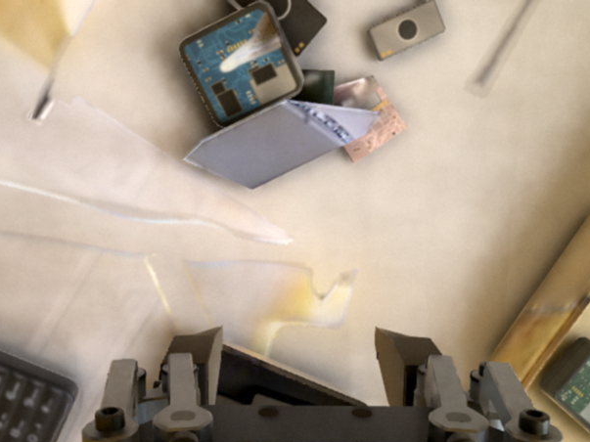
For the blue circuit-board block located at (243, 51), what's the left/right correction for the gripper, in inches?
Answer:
0.8 inches to the left.
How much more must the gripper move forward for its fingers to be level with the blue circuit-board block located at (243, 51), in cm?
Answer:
Approximately 3.7 centimeters.
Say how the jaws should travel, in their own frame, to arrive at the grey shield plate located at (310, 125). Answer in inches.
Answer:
Move the gripper 0.3 inches to the right, 2.9 inches up and 1.9 inches forward.
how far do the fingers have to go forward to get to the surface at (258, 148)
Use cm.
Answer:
Still 4.6 centimeters.
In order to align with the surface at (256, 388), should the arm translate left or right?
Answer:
Left, that's it.
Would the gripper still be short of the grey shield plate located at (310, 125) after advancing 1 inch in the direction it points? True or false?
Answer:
true
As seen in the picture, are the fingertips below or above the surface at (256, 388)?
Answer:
In the picture, the fingertips are above the surface at (256, 388).
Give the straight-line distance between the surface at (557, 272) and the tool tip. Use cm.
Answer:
approx 14.1 centimeters
